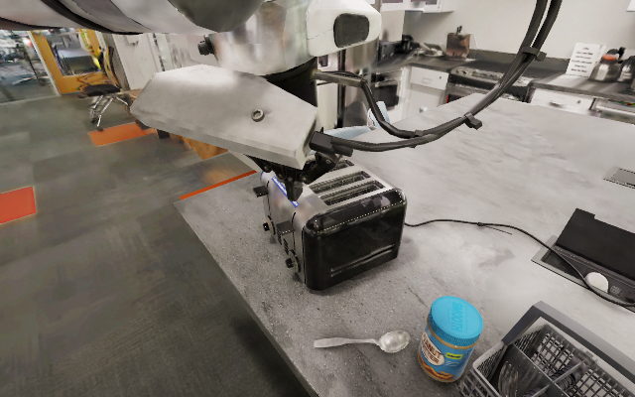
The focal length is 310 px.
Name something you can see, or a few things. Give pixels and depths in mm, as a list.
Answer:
- black outlet lid (578, 233): 733 mm
- blue jar (438, 355): 461 mm
- black cable (632, 301): 623 mm
- silver spoon (388, 345): 543 mm

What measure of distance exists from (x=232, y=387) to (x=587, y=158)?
67.87 inches

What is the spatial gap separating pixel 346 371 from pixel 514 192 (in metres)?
0.773

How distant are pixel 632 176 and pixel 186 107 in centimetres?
137.7

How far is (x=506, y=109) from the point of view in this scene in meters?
1.589

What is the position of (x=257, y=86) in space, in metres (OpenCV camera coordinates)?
(-0.040, -0.074, 0.204)

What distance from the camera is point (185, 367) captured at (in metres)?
1.475

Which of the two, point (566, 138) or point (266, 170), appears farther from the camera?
point (566, 138)

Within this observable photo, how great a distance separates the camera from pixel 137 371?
1.464 meters

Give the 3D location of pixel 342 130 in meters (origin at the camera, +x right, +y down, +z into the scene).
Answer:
(0.129, -0.347, 1.571)

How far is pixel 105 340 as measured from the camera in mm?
1599

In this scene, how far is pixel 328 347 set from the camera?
1.786 ft

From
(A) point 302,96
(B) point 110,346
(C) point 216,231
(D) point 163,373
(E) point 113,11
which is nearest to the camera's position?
(E) point 113,11

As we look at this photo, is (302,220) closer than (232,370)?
Yes

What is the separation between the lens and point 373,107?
0.213 metres

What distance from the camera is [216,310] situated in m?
1.741

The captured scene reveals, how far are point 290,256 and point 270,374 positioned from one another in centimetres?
107.4

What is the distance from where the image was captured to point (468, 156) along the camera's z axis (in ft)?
3.791
